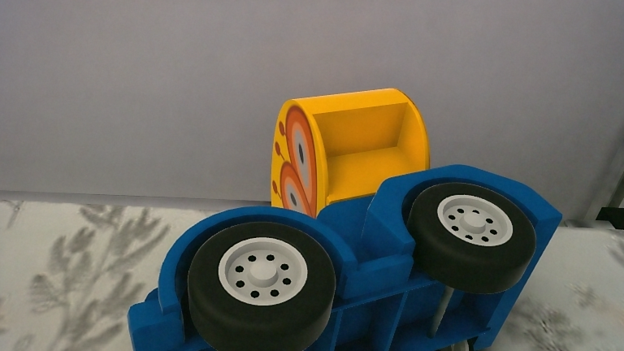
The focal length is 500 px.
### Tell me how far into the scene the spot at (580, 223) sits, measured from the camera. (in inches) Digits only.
8.8

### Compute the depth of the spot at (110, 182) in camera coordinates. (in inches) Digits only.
10.2

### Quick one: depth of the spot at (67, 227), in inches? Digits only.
7.0

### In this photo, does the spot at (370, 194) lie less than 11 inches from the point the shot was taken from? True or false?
true

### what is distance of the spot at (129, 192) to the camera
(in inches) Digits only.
10.4

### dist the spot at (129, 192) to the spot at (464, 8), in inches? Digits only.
7.4

